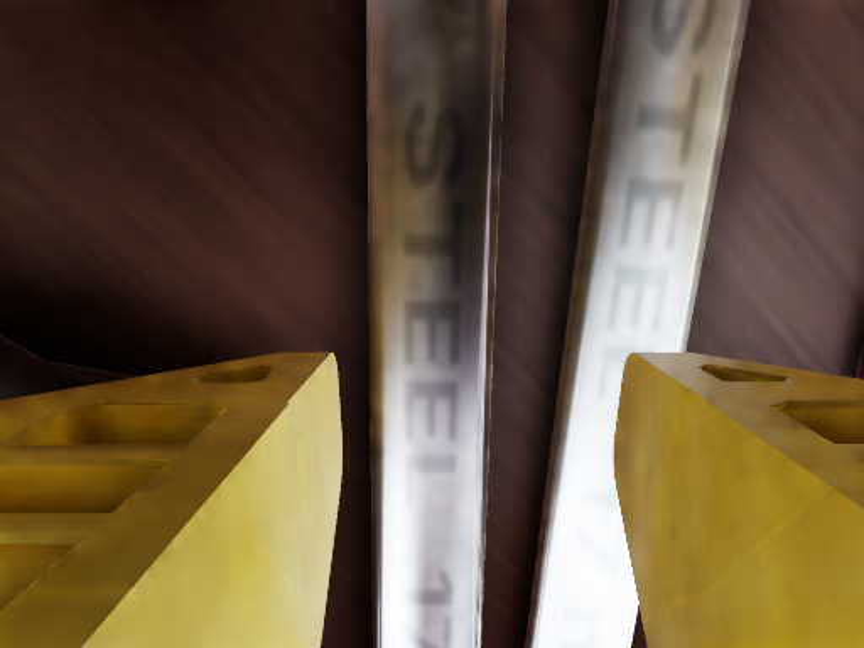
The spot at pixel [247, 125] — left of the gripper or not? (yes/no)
Yes.

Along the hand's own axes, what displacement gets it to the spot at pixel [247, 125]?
Left 2.5 cm, up 2.0 cm and forward 2.5 cm.

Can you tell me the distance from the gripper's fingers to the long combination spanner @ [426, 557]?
Around 2.7 cm.

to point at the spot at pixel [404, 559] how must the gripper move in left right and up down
Left 0.8 cm and down 2.6 cm.

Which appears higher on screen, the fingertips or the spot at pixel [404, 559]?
The fingertips.

